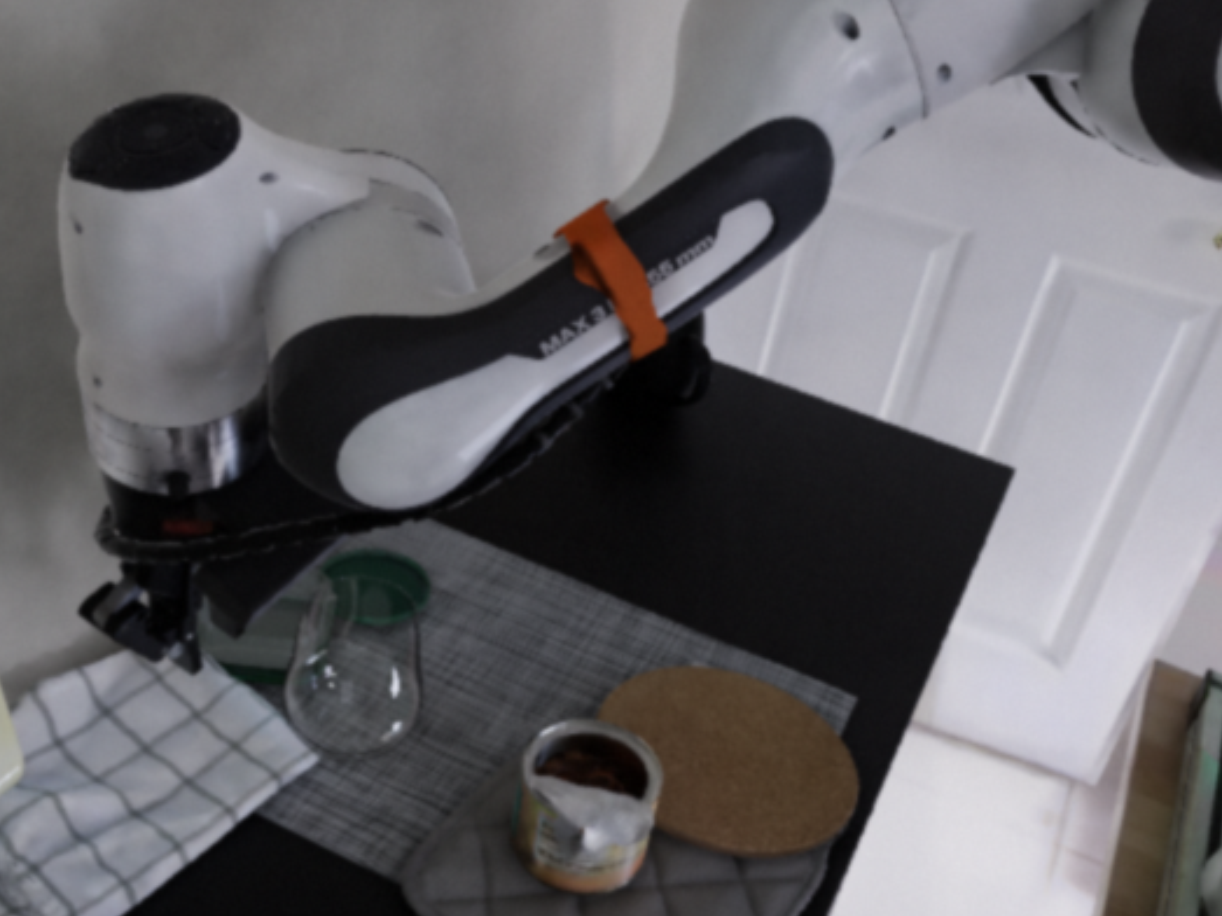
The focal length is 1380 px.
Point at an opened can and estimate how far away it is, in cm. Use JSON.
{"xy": [578, 826], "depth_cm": 78.9}
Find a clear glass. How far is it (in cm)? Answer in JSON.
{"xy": [328, 699], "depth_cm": 84.7}
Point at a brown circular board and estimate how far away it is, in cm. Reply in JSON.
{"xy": [762, 800], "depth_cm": 90.7}
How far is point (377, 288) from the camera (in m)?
0.567
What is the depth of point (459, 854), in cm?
83.5
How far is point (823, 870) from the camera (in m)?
0.876
